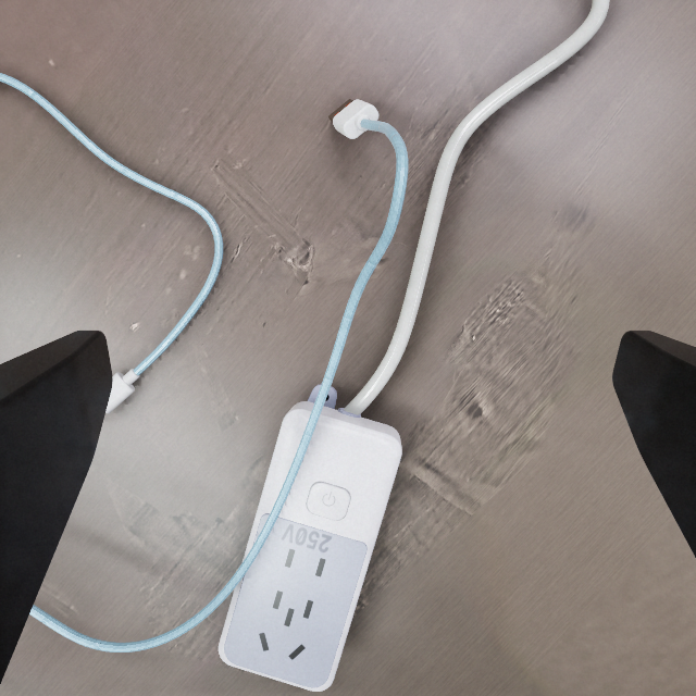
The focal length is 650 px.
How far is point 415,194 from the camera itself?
28.0cm

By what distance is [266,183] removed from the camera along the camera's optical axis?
0.928 feet

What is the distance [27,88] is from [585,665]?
352mm

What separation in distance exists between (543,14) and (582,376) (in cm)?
15.3

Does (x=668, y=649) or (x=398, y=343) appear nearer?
(x=398, y=343)

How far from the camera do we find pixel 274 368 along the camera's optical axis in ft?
0.946

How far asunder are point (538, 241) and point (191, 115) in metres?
0.159

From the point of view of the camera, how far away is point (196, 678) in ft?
0.985

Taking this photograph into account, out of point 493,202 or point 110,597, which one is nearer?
point 493,202

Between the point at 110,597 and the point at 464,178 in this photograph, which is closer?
the point at 464,178

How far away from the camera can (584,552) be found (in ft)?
0.942

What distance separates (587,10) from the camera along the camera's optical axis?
271 mm

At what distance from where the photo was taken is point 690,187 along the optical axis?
0.900 ft

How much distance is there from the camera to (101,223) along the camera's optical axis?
0.944ft

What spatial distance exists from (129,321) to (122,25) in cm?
12.8

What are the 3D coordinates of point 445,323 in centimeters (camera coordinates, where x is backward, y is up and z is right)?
(-28.3, 1.1, 4.2)

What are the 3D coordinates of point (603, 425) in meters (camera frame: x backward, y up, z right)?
(-0.283, -0.034, 0.111)
